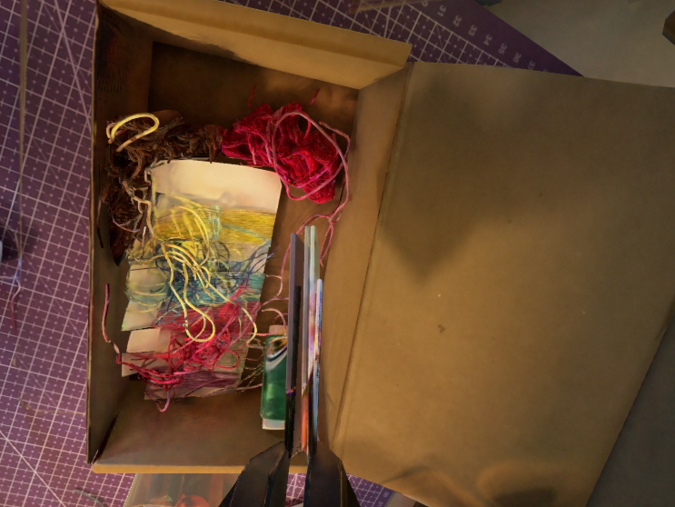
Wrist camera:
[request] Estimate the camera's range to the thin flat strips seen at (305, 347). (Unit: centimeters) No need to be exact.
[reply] Roughly 13 centimetres from the viewpoint.
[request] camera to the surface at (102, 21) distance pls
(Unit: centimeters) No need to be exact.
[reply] Roughly 14 centimetres from the viewpoint.
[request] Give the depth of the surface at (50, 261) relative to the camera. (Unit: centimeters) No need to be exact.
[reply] Approximately 23 centimetres.
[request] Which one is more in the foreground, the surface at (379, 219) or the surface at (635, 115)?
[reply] The surface at (635, 115) is nearer the lens.
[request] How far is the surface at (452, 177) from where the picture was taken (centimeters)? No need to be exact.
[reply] I'd estimate 17 centimetres.
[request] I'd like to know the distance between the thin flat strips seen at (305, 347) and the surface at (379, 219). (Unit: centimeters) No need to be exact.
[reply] I get 8 centimetres.
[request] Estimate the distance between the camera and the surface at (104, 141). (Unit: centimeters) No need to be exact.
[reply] About 16 centimetres.
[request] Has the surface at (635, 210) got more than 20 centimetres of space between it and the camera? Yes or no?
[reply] no
